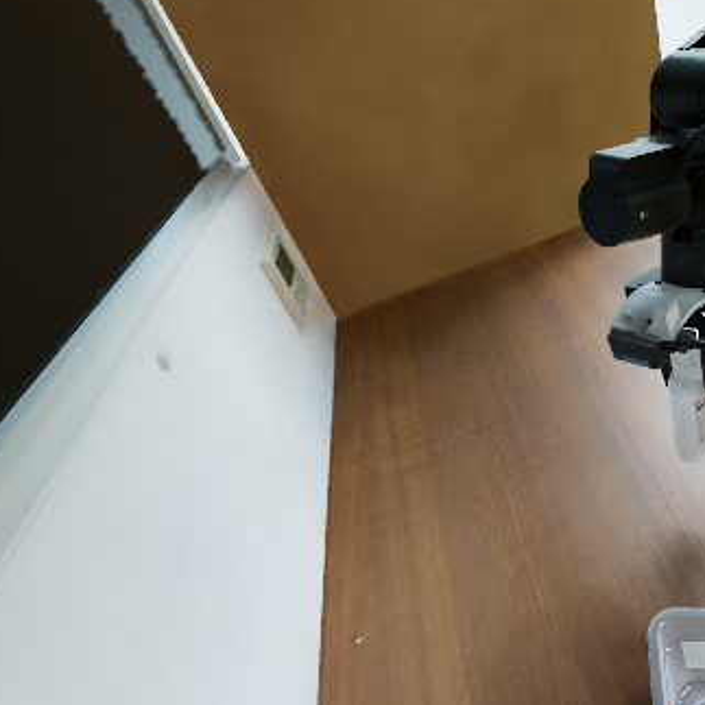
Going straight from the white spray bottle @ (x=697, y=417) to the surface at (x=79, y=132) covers 26.9 inches.
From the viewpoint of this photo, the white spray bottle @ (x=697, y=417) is 16.9 inches away.
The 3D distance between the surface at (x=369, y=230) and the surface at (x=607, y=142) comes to 20.3 inches.
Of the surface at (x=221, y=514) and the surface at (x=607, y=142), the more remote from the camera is the surface at (x=607, y=142).
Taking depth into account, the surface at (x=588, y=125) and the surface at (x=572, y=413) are 23.7 inches apart.
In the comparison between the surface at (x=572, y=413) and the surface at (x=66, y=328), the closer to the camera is the surface at (x=66, y=328).
